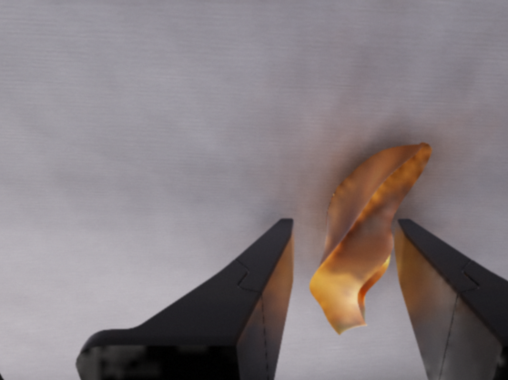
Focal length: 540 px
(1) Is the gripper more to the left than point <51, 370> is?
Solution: Nope.
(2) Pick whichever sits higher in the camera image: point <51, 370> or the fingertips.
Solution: The fingertips.
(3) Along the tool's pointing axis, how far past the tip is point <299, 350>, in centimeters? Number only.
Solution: 3.2
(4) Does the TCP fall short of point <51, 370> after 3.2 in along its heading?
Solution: Nope.
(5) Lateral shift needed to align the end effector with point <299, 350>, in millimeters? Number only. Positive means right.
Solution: -16
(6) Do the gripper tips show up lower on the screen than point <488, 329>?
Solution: Nope.
